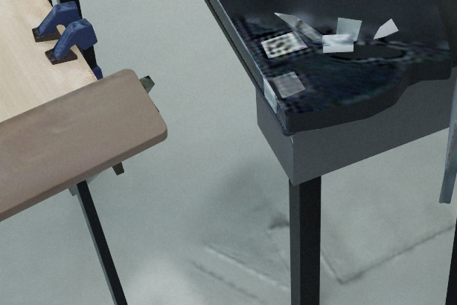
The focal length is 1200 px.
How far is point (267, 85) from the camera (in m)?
1.722
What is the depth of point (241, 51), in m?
1.812
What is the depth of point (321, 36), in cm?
179.0
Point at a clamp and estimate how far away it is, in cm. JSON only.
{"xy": [56, 54], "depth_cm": 168.9}
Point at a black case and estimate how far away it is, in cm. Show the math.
Position in the image: (304, 45)
Edges: (241, 54), (452, 62)
Apparent span = sqrt((452 - 241)^2 + (62 - 54)^2) = 211 px
Physical span: about 31.0 cm
Distance from the camera = focal length * physical span / apparent span = 1200 * 31.0 / 211 = 176.3 cm
